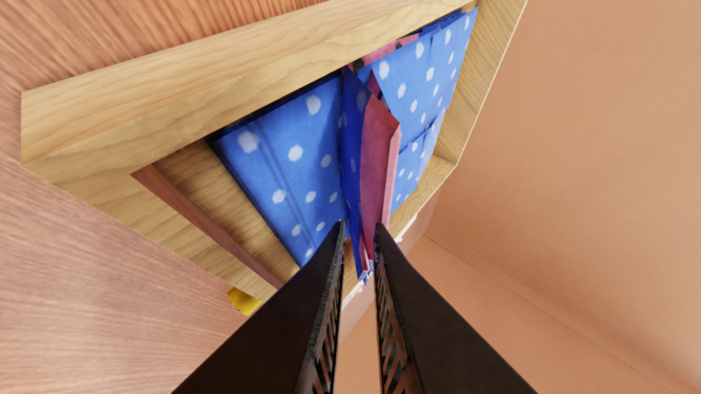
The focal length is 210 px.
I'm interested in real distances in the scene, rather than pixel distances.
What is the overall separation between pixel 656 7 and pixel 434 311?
39.2 cm

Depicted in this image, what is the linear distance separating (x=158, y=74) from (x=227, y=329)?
178 mm

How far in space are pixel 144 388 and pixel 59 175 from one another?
6.79 inches

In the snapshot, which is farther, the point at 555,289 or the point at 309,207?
the point at 555,289

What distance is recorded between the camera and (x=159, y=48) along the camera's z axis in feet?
0.210

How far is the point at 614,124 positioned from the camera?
280 millimetres

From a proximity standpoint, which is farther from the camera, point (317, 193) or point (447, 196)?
point (447, 196)

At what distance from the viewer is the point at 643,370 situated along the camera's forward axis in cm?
49.9

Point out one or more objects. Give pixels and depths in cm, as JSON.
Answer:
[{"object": "polo shirt", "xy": [379, 156], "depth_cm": 8.3}]

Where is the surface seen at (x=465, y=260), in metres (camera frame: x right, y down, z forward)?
(0.386, 0.214, 0.696)

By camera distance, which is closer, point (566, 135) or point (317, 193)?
point (317, 193)

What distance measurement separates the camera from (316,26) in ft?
0.220

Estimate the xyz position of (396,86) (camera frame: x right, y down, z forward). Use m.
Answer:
(0.029, -0.069, 0.130)

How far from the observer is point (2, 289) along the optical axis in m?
0.064

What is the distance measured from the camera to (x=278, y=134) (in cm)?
9.4

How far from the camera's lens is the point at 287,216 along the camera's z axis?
12.8 cm

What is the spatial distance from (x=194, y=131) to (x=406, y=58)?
125 mm

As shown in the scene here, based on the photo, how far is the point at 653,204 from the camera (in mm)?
309
